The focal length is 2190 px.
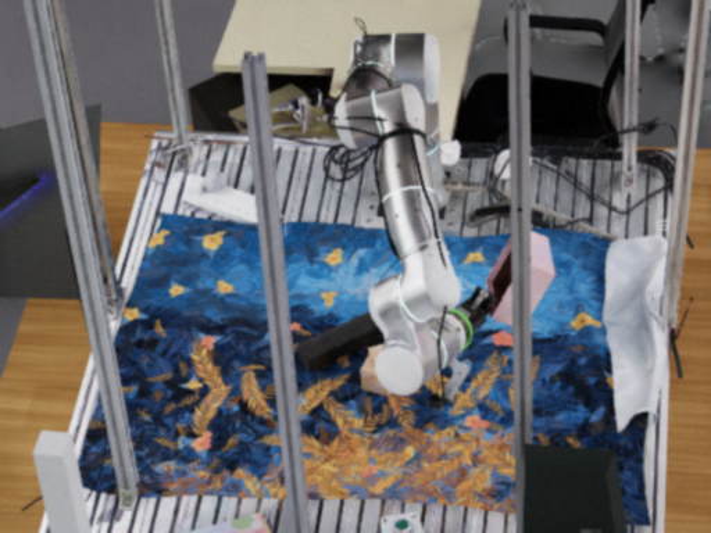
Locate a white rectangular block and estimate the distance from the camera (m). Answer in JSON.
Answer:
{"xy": [204, 192], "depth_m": 4.918}

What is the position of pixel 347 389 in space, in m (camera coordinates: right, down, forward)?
(-0.016, 0.251, 4.487)

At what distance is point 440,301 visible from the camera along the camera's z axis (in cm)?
404.4

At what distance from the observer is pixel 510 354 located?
4.534 meters

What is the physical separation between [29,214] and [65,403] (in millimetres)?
495

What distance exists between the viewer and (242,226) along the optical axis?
191.12 inches

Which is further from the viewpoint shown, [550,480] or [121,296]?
[121,296]

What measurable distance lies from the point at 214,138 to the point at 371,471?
1118 millimetres

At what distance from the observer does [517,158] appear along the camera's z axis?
11.585 ft

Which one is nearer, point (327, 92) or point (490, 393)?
point (490, 393)

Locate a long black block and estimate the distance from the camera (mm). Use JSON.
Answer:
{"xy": [327, 351], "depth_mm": 4515}

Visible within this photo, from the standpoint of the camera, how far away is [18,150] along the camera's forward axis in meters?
5.466

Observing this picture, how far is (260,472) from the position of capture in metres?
4.336

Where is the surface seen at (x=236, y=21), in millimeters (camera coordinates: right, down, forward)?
(-296, -611, 5470)

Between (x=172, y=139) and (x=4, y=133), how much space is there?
583 mm

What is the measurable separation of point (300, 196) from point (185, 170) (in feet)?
0.934

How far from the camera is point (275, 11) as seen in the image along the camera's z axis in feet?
18.013

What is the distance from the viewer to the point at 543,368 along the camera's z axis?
449.9cm

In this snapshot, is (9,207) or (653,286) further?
(9,207)
